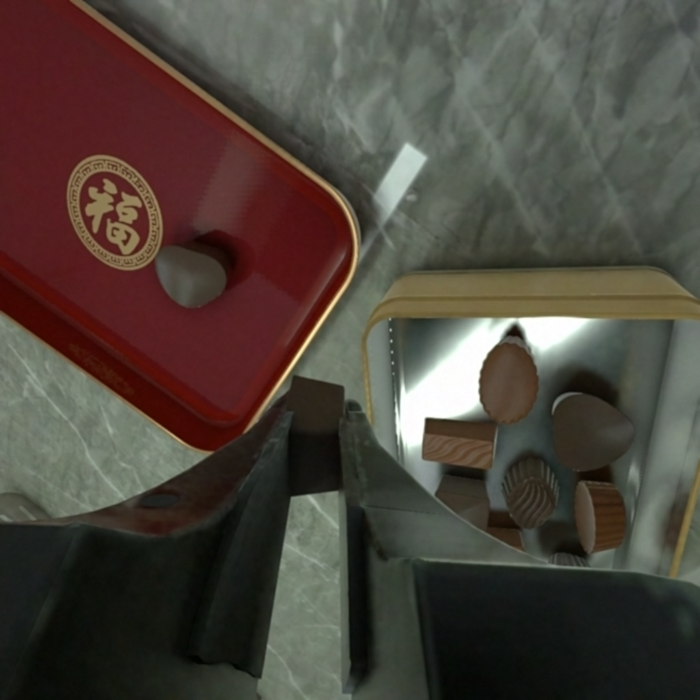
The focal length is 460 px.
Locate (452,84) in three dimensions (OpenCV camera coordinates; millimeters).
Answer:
(38, -99, 170)

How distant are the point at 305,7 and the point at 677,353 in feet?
0.639

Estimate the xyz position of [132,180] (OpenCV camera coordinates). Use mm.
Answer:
(-105, -82, 220)

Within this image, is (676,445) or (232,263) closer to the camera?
(676,445)

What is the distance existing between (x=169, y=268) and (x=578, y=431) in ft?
0.644

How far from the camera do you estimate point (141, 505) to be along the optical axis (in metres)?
0.065

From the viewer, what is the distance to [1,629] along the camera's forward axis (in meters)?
0.027

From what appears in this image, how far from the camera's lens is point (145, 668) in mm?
43

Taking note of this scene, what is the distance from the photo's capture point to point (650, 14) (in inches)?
5.79

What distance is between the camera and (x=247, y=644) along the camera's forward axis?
0.276 ft

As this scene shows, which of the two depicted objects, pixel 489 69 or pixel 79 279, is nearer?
pixel 489 69

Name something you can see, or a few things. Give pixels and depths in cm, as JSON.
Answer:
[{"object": "brown oblong chocolate", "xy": [595, 509], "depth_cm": 19.9}, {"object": "dark chocolate", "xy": [578, 433], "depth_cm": 19.2}, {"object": "brown rectangular chocolate", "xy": [478, 447], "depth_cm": 21.1}]

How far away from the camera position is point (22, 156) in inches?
9.12

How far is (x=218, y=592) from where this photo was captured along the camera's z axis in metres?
0.060

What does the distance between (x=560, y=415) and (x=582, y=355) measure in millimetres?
28

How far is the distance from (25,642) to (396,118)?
19.1 cm

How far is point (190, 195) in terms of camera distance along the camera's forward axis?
0.214 m

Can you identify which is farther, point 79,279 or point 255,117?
point 79,279
